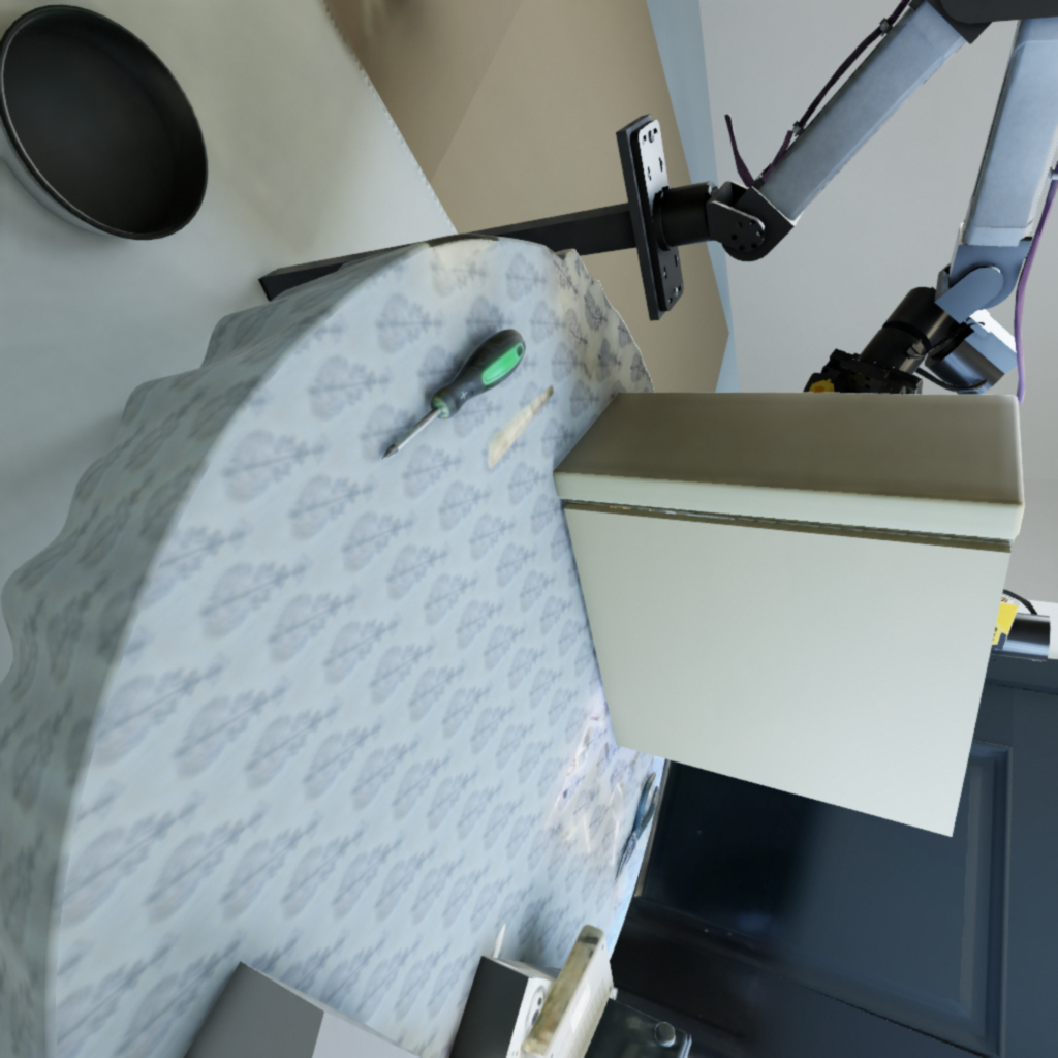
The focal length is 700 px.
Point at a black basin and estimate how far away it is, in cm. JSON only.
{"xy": [142, 151], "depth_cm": 96.5}
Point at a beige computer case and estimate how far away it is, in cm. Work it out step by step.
Position in the image: (895, 559)
Edge pixels: (568, 524), (996, 619)
Span in the image = √((996 − 568)² + (619 − 524)²) = 438 px
True span ≈ 35.3 cm
Distance = focal length × true span / span in the image = 700 × 35.3 / 438 = 56.4 cm
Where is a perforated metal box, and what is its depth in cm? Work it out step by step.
Position in the image: (491, 1016)
Edge pixels: (467, 1001), (534, 1022)
Span in the image = √((534 − 467)² + (1022 − 1001)²) = 70 px
True span ≈ 6.1 cm
Distance = focal length × true span / span in the image = 700 × 6.1 / 70 = 61.0 cm
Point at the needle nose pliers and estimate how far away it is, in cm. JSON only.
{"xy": [629, 848], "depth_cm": 89.5}
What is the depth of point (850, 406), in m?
0.62
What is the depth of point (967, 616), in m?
0.53
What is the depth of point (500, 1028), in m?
0.58
